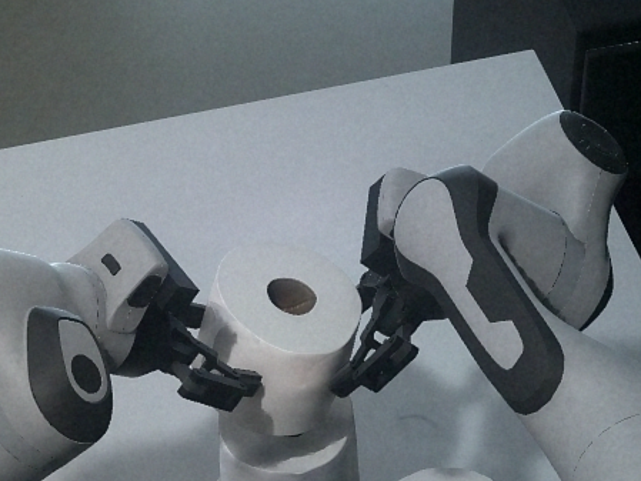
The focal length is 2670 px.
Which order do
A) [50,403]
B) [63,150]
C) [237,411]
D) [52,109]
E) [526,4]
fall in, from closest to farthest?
1. [50,403]
2. [237,411]
3. [63,150]
4. [526,4]
5. [52,109]

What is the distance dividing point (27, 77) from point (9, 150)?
120.9 cm

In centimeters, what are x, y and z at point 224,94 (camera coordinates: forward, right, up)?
(409.4, -14.7, 22.4)

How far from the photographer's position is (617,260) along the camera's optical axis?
2.811 meters

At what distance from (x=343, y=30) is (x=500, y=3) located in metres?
0.728

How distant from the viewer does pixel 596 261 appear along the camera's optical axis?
2.073 metres

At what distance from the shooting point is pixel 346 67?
413.9 centimetres

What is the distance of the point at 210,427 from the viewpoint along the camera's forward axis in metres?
2.647

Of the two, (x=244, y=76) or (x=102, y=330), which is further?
(x=244, y=76)

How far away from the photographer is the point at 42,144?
9.624 ft

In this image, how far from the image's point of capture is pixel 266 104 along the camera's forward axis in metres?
2.980

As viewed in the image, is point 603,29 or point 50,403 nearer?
point 50,403

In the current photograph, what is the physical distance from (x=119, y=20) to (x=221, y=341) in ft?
6.610

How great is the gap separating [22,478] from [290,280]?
1.181ft

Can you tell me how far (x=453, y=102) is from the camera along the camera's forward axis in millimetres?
2984

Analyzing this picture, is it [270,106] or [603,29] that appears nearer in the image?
[270,106]

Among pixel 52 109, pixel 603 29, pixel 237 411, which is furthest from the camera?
pixel 52 109

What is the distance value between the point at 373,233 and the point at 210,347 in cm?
19.5

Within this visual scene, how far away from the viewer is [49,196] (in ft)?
9.438

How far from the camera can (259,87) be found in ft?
13.470

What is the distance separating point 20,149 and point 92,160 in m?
0.082

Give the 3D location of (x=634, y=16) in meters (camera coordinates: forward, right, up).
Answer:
(3.180, 0.374, 0.267)

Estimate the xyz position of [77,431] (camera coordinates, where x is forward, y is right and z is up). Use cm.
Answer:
(201.1, -18.3, -14.5)
